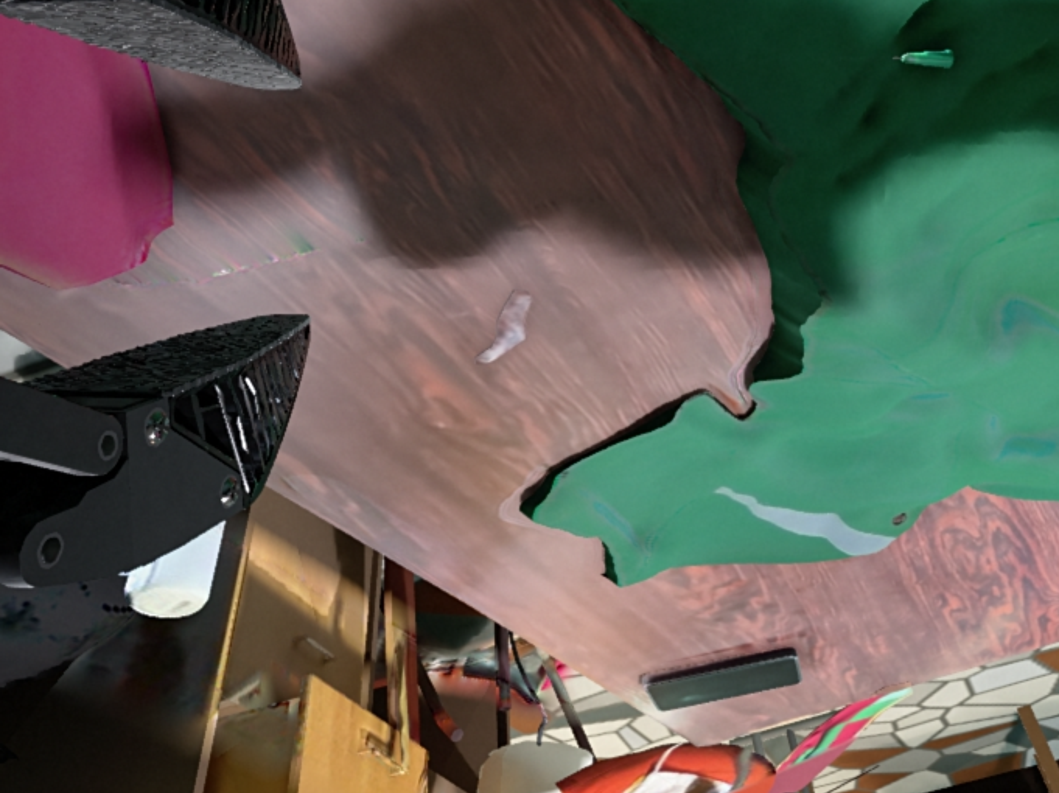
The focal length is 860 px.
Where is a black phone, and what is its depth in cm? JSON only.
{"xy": [739, 684], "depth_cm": 83.9}
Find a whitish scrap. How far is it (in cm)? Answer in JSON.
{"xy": [507, 321], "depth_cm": 46.1}
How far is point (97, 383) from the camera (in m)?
0.134
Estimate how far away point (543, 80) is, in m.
0.366
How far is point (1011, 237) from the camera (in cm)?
45.7
